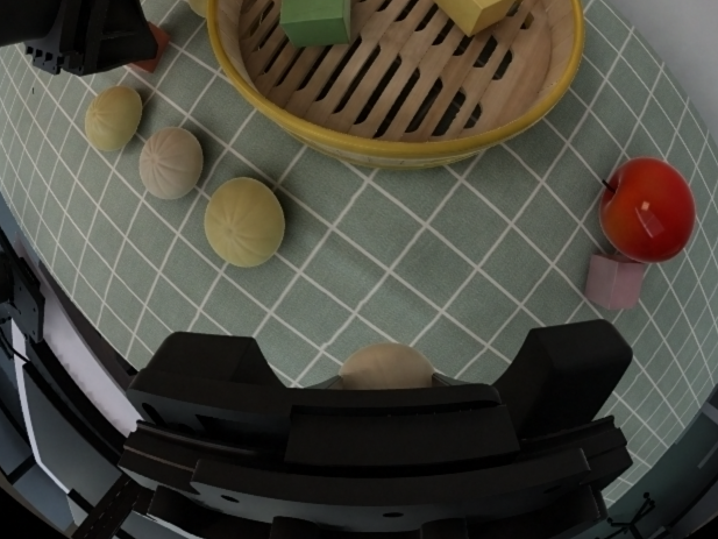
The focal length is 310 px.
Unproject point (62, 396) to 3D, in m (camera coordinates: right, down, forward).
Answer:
(-0.427, 0.193, 0.283)

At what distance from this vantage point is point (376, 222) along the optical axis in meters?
0.203

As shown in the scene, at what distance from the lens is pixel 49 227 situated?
0.223m

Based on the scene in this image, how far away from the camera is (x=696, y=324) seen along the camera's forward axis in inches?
8.06

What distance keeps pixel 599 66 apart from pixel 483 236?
0.181m

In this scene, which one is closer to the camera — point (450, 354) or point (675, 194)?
point (675, 194)

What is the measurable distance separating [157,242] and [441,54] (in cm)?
24.5

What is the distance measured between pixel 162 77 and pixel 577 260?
359 mm

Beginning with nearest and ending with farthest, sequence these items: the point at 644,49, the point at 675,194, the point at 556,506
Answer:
the point at 556,506 < the point at 675,194 < the point at 644,49

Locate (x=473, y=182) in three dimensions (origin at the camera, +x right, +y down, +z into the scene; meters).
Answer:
(0.075, -0.057, 0.192)

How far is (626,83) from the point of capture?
0.160m

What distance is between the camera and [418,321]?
0.216 meters

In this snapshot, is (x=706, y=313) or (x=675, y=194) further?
(x=706, y=313)

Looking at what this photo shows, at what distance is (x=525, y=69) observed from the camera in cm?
14.7

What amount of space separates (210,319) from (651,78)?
439mm

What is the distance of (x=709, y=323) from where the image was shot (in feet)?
0.667

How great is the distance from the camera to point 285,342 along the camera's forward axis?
0.227 meters
